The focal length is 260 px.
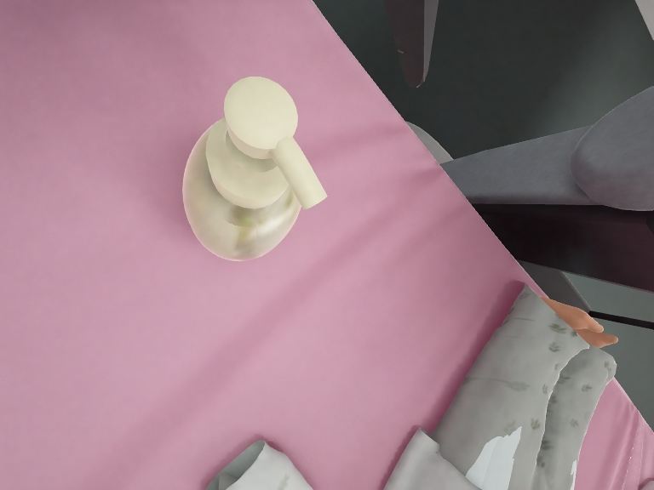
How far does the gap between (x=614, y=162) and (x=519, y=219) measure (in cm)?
15.0

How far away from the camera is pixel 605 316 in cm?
85.7

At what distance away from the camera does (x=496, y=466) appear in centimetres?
23.2

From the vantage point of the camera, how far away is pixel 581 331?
30.9 cm

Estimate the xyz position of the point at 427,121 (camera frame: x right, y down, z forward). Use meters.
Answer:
(0.454, -0.563, 1.186)

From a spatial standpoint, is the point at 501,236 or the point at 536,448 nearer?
the point at 536,448

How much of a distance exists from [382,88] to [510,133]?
765 mm

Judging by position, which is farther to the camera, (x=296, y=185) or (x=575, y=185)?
(x=575, y=185)

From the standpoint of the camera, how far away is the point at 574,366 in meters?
0.286

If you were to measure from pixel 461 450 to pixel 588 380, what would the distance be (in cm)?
16.5

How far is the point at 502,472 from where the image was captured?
0.231 metres

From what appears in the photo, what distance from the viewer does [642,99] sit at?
258mm

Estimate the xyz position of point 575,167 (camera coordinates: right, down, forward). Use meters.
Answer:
(0.264, -0.083, 0.277)

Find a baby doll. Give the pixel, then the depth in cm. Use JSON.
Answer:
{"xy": [492, 477], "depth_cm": 22.9}

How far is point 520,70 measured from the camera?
138.7cm

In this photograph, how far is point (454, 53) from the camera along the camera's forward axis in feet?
4.065

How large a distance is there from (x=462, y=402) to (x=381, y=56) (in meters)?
1.281

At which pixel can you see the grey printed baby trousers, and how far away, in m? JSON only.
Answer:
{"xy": [553, 396], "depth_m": 0.278}
